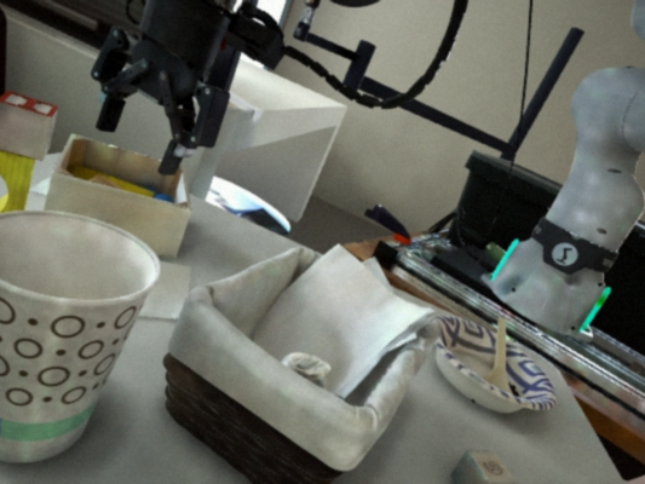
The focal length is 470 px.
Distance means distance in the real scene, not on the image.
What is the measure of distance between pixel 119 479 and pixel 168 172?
304 millimetres

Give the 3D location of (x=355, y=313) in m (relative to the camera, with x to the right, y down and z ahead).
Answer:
(0.027, 0.061, 0.397)

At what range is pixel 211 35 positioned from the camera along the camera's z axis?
44.1 centimetres

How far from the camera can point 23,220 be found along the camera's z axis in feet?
0.822

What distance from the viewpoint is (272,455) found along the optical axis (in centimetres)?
28.2

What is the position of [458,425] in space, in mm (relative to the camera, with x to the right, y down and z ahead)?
(127, 172, 443)

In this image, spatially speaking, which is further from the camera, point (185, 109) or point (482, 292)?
point (482, 292)

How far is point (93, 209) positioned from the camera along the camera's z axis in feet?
1.508

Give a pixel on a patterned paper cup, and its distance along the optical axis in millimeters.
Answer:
(62, 310), 203 millimeters

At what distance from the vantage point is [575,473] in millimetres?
450

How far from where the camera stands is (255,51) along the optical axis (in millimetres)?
504

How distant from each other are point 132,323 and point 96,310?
0.036 m

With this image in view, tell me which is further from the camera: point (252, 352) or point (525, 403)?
point (525, 403)

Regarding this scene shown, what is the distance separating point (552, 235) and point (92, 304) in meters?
0.665

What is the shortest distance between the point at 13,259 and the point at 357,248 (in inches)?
25.51

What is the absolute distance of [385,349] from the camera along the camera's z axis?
1.143 feet

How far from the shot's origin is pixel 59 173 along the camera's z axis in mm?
439

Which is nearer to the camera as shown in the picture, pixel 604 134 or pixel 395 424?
pixel 395 424
